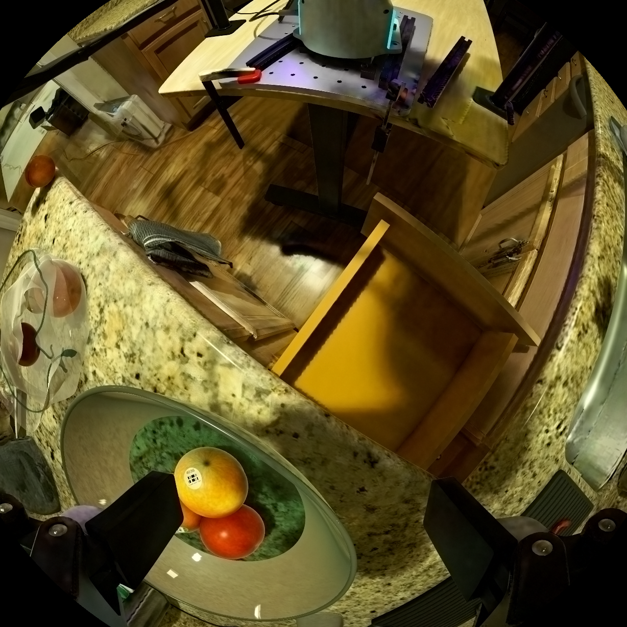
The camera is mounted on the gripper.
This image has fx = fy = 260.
From the lens, the air cleaner at pixel [134, 123] is about 1.006 metres away.
From the lens, the spot at pixel [242, 370] is about 0.227 metres away.
From the lens, the hanging dish towel at pixel [182, 260] is about 0.414 metres away.
